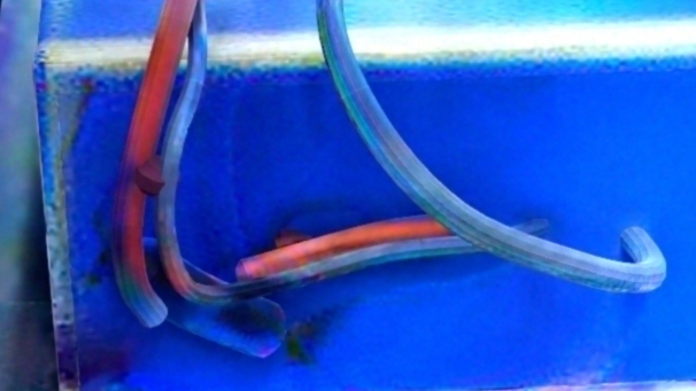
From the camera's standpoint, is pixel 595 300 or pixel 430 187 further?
pixel 595 300

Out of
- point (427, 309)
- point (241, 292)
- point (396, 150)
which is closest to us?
point (396, 150)

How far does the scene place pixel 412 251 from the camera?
576mm

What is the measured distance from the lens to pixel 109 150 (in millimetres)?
577

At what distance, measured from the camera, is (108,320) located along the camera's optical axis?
1.972ft

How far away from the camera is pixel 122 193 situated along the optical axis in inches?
21.26

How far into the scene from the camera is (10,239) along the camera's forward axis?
73.2cm

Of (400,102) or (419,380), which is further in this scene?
(419,380)

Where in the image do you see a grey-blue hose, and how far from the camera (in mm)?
[470,223], 507 mm

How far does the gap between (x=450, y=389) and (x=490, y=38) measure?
96 mm

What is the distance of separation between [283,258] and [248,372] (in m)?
0.048

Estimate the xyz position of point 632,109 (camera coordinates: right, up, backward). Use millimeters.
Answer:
(66, 20, -580)

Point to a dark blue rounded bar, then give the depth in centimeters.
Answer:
(237, 330), 58.5 centimeters

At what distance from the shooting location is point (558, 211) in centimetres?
59.3

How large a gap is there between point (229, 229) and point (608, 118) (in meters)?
0.093

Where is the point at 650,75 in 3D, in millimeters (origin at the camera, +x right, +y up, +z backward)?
(70, 28, -576)

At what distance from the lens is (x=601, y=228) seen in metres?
0.597

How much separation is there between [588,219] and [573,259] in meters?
0.081

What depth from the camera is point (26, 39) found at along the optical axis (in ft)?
2.768
